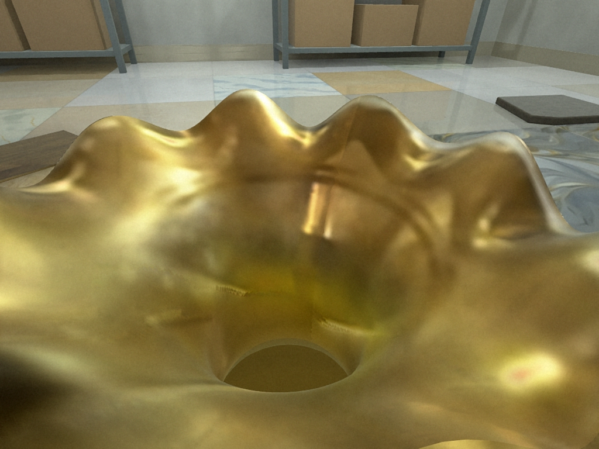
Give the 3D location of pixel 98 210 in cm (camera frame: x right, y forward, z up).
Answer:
(-4.6, 7.4, 0.3)

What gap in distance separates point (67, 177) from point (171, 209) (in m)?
0.024

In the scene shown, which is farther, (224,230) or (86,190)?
(224,230)

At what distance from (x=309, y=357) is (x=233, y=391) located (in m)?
0.155

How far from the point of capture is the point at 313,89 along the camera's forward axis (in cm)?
164.0

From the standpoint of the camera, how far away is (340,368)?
0.188m

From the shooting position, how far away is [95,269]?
0.062 metres

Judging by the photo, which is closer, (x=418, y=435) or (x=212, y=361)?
(x=418, y=435)

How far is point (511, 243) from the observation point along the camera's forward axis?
0.063 metres

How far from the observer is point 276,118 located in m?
0.109

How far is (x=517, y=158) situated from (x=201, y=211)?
0.263 ft

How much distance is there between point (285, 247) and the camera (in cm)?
10.6

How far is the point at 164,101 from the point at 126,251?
5.083 feet

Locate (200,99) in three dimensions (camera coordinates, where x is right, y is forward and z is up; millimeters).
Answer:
(-443, 1447, 558)

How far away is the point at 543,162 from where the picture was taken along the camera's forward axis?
91.1cm

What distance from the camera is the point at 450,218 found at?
0.249 feet

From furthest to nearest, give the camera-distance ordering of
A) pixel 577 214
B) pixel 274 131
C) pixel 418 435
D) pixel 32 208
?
pixel 577 214, pixel 274 131, pixel 32 208, pixel 418 435

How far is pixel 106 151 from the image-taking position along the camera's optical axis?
83 millimetres

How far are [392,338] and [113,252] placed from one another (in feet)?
0.201

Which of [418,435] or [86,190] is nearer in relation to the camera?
[418,435]

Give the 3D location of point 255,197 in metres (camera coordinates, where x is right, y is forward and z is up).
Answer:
(-0.014, 0.101, 0.009)

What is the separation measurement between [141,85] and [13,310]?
194.4 centimetres

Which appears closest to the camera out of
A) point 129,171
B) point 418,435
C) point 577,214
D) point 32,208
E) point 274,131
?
point 418,435
